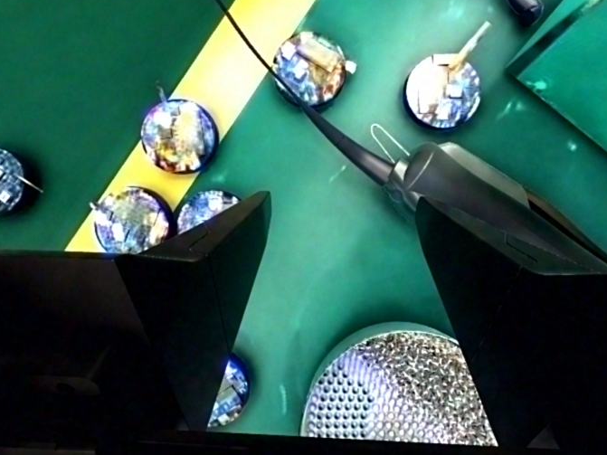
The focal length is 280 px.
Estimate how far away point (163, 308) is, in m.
0.05
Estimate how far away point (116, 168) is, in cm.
18.5
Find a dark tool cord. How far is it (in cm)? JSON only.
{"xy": [346, 146], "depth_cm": 14.6}
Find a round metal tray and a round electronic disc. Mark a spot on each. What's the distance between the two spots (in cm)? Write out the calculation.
Round metal tray: pixel (373, 416), depth ≈ 16.2 cm
Round electronic disc: pixel (456, 91), depth ≈ 16.5 cm
Difference in the image plane ≈ 19.7 cm
Depth difference = 16.5 − 16.2 = 0.3 cm
Straight-line distance = √(difference in the image plane² + depth difference²) = √(19.7² + 0.3²) = 19.7 cm
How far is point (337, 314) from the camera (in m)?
0.17
